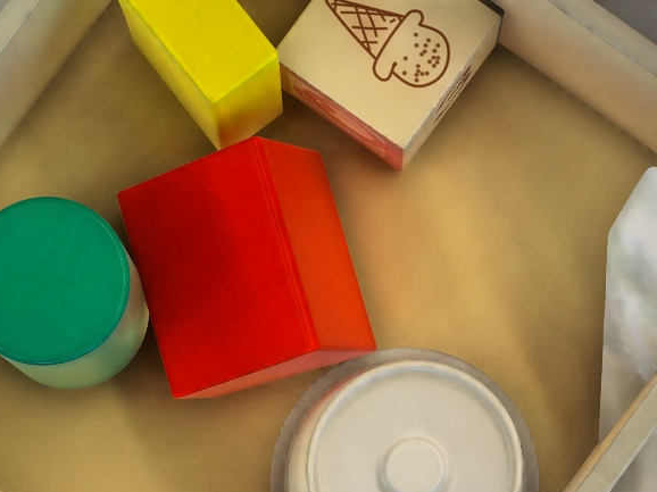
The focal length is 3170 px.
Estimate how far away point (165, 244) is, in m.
0.568
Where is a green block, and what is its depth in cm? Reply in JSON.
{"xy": [49, 272], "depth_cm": 53.4}
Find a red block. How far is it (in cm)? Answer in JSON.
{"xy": [227, 234], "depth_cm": 56.0}
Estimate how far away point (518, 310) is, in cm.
59.0
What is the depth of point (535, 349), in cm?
58.9
